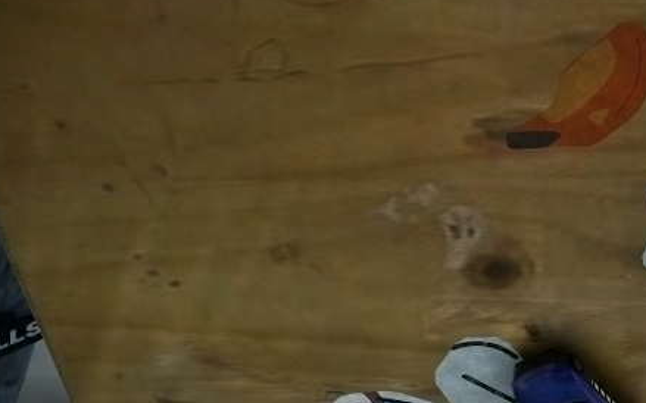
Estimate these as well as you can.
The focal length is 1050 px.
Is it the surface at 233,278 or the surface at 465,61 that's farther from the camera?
The surface at 233,278
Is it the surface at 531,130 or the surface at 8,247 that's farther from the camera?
The surface at 8,247
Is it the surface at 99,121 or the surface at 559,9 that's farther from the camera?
The surface at 99,121
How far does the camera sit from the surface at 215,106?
Around 38.4 cm
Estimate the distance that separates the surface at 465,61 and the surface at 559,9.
Around 3.6 cm
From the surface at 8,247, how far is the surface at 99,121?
Around 8.6 cm
